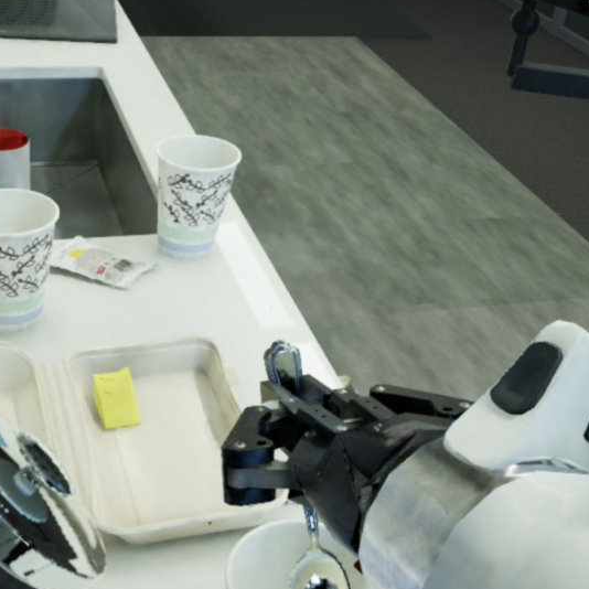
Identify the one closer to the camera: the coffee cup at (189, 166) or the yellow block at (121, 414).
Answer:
Of the coffee cup at (189, 166) and the yellow block at (121, 414), nearest the camera position is the yellow block.
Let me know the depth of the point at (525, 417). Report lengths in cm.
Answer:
In camera coordinates, the point at (525, 417) has a depth of 35.4 centimeters.
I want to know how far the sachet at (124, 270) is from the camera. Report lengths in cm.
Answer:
The photo places the sachet at (124, 270) at a depth of 103.9 centimeters.
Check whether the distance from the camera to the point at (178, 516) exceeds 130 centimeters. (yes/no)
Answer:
No.
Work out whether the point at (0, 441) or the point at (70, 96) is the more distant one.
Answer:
Ranking the point at (0, 441) and the point at (70, 96) by depth, the farther comes out as the point at (70, 96).
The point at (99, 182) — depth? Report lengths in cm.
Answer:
The point at (99, 182) sits 159.3 centimeters from the camera.
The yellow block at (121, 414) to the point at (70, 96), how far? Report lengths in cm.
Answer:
The distance from the yellow block at (121, 414) to the point at (70, 96) is 87.7 centimeters.
